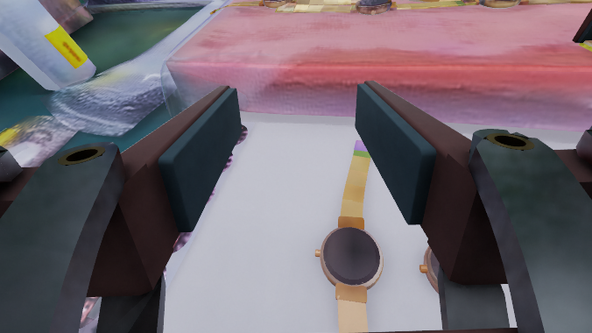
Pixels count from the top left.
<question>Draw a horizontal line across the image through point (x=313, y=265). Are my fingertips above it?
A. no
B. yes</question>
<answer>B</answer>
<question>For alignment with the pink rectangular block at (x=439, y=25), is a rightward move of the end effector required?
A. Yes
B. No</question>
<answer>A</answer>
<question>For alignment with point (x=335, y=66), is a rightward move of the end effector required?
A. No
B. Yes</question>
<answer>B</answer>
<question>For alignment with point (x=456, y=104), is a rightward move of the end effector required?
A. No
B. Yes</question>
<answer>B</answer>
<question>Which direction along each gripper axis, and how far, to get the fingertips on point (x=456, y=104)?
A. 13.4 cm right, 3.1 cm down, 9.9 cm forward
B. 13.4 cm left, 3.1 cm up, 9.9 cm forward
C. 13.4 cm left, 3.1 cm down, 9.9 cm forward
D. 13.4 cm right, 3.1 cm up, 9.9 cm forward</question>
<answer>A</answer>
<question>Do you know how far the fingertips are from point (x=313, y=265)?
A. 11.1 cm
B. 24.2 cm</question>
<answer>A</answer>
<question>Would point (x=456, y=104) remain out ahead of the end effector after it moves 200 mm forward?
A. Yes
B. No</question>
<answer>B</answer>
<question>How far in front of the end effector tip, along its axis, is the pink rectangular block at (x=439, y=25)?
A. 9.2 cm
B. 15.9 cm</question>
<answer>B</answer>
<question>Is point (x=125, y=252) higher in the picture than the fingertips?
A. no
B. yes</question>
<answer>A</answer>
